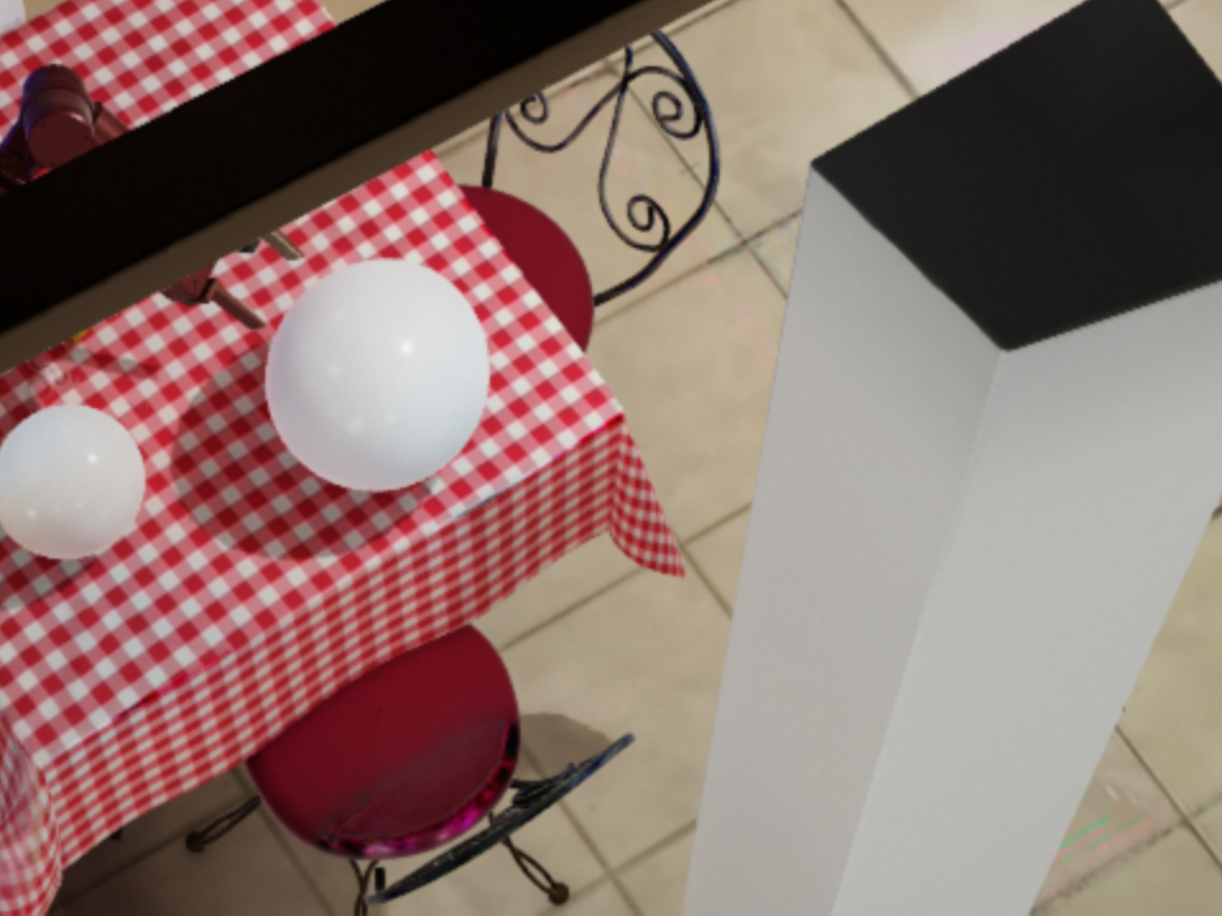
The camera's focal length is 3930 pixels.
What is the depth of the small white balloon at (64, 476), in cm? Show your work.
Real size ≈ 14.3 cm
Opposite edges: (33, 415), (101, 550)
Apparent size = √((101 - 33)² + (550 - 415)²) = 151 px
Depth = focal length · real size / apparent size = 3930 · 14.3 / 151 = 372.2 cm
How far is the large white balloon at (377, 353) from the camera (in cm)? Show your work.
Real size ≈ 21.9 cm
Opposite edges: (377, 260), (377, 489)
Apparent size = 489 - 260 = 229 px
Depth = focal length · real size / apparent size = 3930 · 21.9 / 229 = 375.8 cm
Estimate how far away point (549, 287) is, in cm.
427.0
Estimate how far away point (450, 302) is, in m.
3.752
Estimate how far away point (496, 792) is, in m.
3.997
